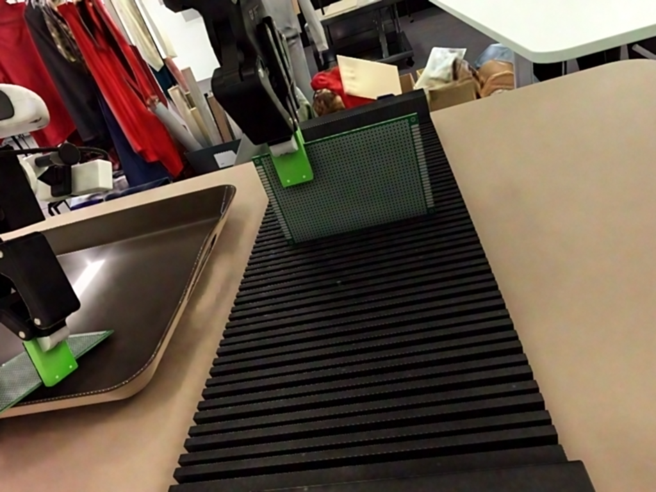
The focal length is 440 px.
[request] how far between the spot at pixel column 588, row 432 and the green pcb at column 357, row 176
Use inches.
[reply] 8.1
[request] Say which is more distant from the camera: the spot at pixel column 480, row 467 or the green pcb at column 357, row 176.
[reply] green pcb at column 357, row 176
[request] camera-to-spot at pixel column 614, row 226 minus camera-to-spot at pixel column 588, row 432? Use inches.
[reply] 4.1
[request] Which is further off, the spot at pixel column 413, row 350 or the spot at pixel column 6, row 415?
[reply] spot at pixel column 6, row 415
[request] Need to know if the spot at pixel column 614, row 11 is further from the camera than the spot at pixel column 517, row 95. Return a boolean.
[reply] true
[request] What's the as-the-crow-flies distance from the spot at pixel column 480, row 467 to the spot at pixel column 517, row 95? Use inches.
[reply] 19.3
